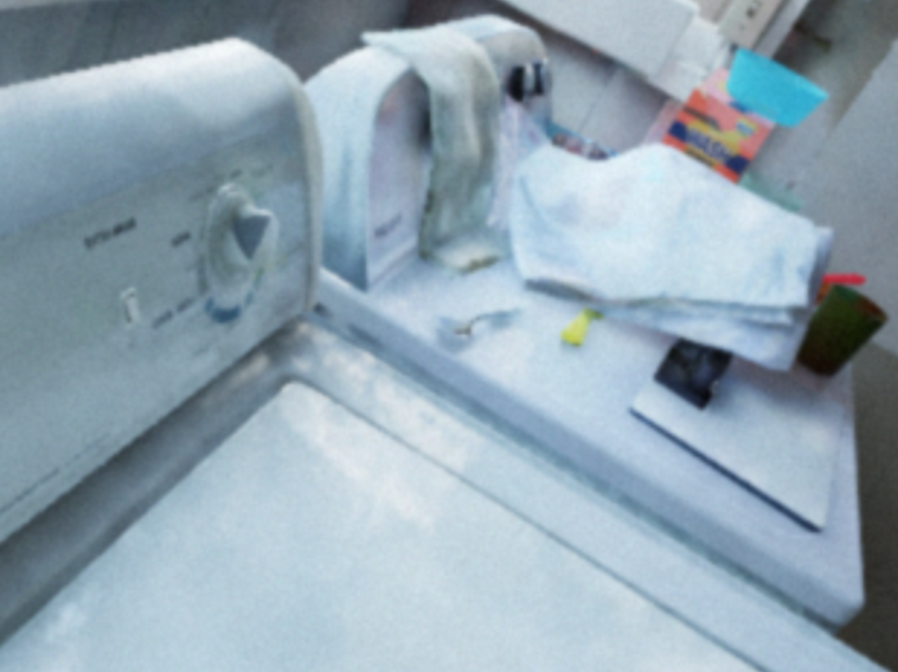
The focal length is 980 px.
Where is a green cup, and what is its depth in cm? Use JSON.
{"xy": [855, 315], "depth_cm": 113.3}
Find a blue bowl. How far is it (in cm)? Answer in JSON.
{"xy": [754, 77], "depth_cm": 113.4}
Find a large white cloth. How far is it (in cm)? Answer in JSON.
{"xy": [626, 242], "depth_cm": 105.2}
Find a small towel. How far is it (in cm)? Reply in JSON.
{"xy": [460, 132], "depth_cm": 100.0}
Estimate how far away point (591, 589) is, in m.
0.676
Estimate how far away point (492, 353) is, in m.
0.902
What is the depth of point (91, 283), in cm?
52.8
